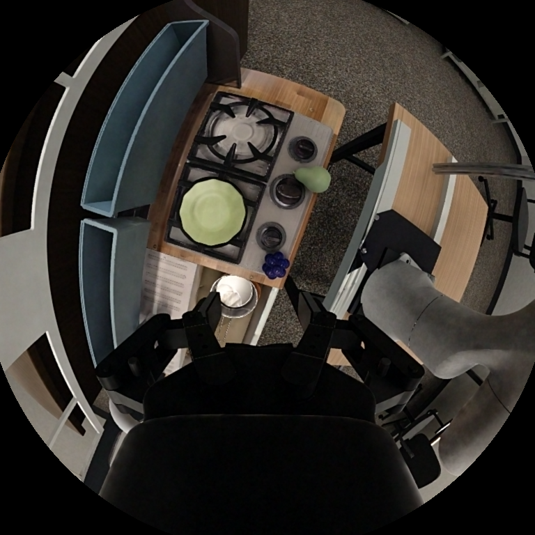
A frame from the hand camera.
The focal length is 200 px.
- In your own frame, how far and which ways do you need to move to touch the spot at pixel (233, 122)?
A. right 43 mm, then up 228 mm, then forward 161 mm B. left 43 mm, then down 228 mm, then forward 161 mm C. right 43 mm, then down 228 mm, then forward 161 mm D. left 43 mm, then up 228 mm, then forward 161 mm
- D.
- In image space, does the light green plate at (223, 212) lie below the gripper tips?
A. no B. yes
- A.
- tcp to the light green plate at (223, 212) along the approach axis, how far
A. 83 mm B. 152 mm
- B.
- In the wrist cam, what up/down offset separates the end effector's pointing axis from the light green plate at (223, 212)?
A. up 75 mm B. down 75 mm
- A.
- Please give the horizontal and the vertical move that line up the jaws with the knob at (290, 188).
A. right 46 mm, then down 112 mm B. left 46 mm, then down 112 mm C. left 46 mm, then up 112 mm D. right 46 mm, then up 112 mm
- D.
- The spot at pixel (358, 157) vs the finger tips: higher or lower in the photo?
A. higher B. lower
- A.
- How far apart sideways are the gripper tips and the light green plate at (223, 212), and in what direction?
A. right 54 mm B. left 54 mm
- B.
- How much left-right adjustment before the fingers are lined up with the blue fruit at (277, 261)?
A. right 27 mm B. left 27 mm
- A.
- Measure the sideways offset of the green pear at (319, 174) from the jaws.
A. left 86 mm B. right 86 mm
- B.
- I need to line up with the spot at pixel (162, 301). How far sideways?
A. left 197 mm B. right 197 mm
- A.
